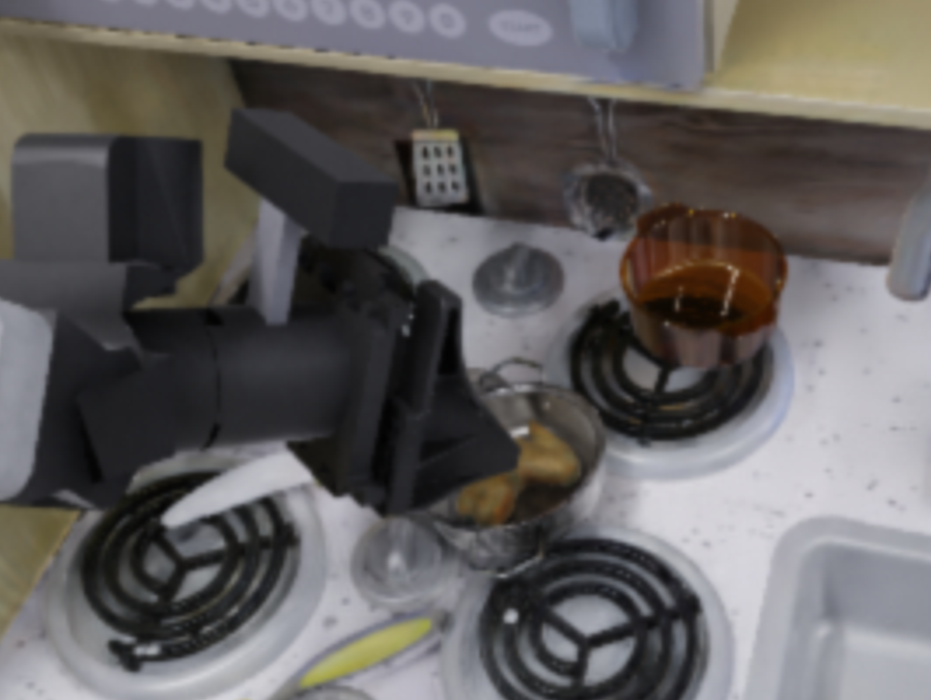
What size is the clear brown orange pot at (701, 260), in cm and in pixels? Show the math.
Physical size ≈ 8.8 cm
Opposite edges: (619, 274), (780, 301)
Size in the image = √((780 − 619)² + (301 − 274)²) = 163 px
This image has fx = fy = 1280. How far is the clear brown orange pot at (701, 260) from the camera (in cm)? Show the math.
Depth = focal length × physical size ÷ size in the image = 1280 × 8.8 ÷ 163 = 69.1 cm
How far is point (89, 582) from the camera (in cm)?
61.2
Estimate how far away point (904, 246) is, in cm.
53.9
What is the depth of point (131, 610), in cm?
60.2
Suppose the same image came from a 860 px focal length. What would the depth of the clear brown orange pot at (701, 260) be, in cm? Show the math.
Depth = focal length × physical size ÷ size in the image = 860 × 8.8 ÷ 163 = 46.4 cm
